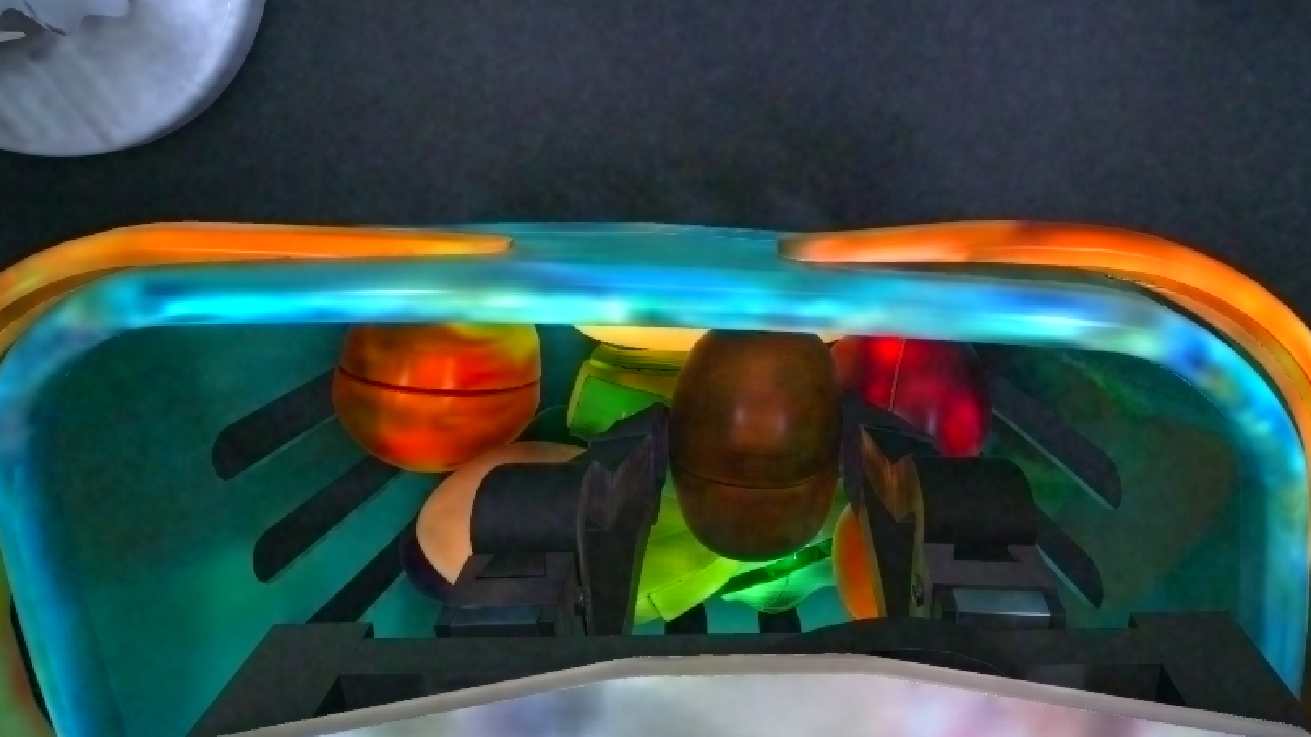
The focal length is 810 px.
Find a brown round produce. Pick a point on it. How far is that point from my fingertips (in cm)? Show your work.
Where the fingertips would meet: pixel (754, 416), depth ≈ 22.0 cm
Brown round produce: pixel (785, 472), depth ≈ 19.0 cm
Ahead = object depth − fingertip depth = 19.0 − 22.0 = -3.0 cm
Right of the fingertips ≈ 0.7 cm
Down from the fingertips ≈ 0.8 cm
Total distance = √(ahead² + right² + down²) = √((-3.0)² + 0.7² + 0.8²) = 3.2 cm
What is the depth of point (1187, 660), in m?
0.117
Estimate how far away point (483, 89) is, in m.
0.251
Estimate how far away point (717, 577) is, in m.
0.264
